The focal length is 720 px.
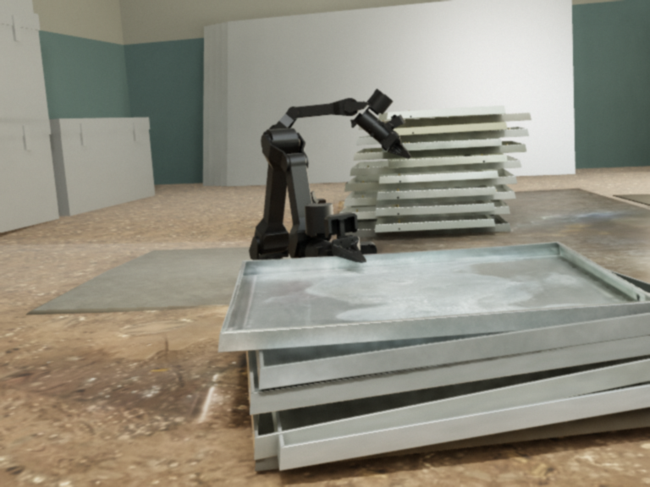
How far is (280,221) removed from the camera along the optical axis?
66.86 inches

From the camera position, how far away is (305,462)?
85.2cm

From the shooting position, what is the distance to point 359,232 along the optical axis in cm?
257.8

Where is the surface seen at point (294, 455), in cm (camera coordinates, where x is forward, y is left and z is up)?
(85.1, 3.7, -25.1)

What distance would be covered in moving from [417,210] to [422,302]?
4.511 ft

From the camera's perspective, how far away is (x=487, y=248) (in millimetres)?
1364

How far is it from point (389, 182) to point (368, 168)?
132 millimetres

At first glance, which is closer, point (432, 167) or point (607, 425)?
point (607, 425)

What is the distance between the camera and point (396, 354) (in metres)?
0.909

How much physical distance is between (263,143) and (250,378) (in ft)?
2.451

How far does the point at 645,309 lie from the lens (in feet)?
3.196

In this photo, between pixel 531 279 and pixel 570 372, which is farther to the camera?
pixel 531 279

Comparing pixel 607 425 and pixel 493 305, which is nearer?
pixel 607 425

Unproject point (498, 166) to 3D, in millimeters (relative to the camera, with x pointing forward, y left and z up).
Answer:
(2545, -615, 271)

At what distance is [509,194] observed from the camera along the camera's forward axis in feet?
8.301

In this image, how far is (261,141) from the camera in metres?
1.594

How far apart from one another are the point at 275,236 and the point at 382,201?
969 mm
